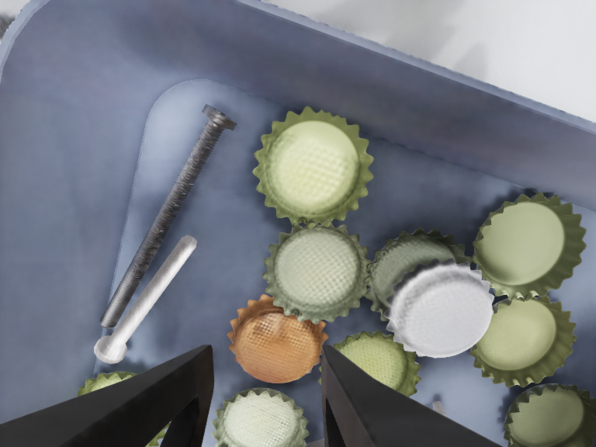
Work out how far the white bottle cap located at (442, 320) is from the camera's viewpoint. -> 92 millimetres
At what distance from the camera does the spot at (280, 110) appear? -> 92 millimetres
From this vantage point, how far off is the silver screw located at (103, 349)? -> 101 millimetres
Calculate the distance from the copper bottle cap located at (261, 349) to the white bottle cap located at (442, 320). -> 54 millimetres
Would you say the spot at (103, 112) is behind the spot at (595, 337), depth-wise, from the camera's view? -> no
